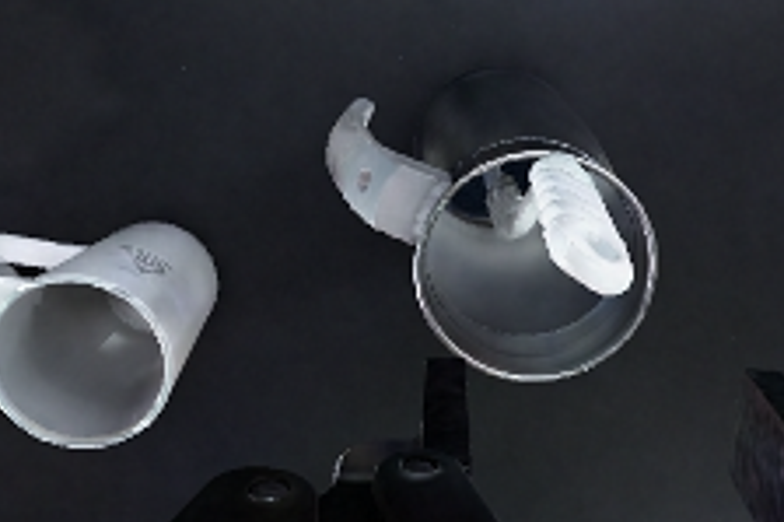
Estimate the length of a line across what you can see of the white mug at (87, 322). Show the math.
Real size ≈ 9.9 cm
Endpoints: (81, 245), (97, 447)
Size in the image = √((97 - 81)² + (447 - 245)²) = 203 px
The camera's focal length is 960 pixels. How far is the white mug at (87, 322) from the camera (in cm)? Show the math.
Depth = focal length × real size / size in the image = 960 × 9.9 / 203 = 46.8 cm
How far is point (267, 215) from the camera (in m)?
0.55
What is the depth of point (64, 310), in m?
0.51
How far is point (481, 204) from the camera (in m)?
0.47
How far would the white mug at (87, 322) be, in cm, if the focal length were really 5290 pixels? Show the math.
Depth = focal length × real size / size in the image = 5290 × 9.9 / 203 = 258.0 cm
